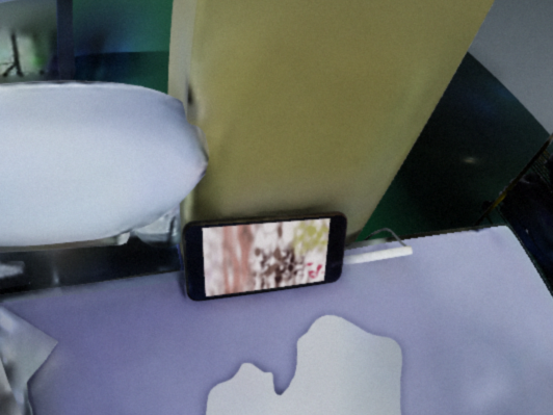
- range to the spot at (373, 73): 257 mm
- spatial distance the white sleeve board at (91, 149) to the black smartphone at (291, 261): 217 mm
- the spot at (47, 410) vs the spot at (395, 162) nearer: the spot at (47, 410)
